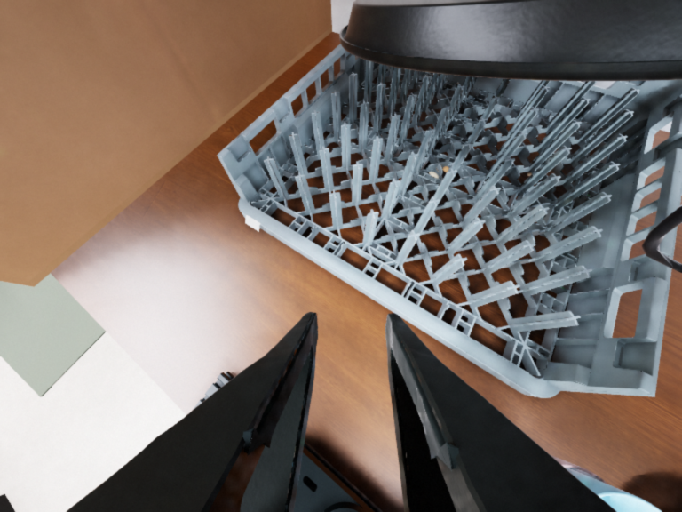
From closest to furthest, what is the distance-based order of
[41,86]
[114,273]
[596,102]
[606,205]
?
[41,86] → [606,205] → [114,273] → [596,102]

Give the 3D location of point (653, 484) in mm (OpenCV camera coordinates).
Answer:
(320, 235, 222)

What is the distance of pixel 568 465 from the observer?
167 millimetres

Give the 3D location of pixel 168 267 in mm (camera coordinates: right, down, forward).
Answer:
(-272, 17, 342)

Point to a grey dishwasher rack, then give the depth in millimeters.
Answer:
[636, 106], 347 millimeters

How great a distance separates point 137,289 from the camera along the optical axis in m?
0.330

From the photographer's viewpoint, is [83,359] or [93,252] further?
[83,359]

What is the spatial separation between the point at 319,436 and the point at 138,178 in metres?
0.498

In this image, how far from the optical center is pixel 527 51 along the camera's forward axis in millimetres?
97

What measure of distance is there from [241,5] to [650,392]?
0.719 metres

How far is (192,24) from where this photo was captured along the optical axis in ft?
1.117

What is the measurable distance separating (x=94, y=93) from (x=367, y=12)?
383 mm

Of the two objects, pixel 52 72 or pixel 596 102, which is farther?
pixel 596 102

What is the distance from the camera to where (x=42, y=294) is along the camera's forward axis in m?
1.126

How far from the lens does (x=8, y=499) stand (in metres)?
0.823

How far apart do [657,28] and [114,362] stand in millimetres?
1571

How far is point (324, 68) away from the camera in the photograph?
35.8 cm

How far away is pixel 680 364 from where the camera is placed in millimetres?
261
